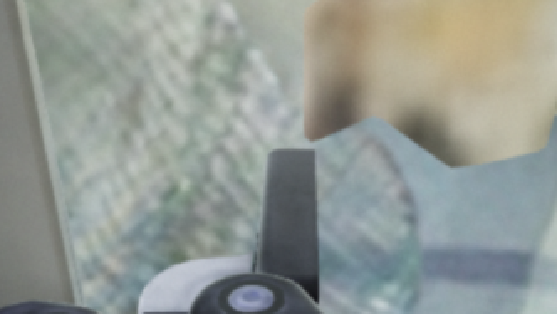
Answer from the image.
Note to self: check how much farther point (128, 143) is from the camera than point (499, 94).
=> 97 millimetres
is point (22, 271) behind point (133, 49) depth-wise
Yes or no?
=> No
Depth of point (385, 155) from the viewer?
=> 332 millimetres
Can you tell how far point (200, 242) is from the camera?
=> 346 millimetres
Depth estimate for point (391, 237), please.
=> 341 millimetres
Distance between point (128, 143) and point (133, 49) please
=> 26 millimetres
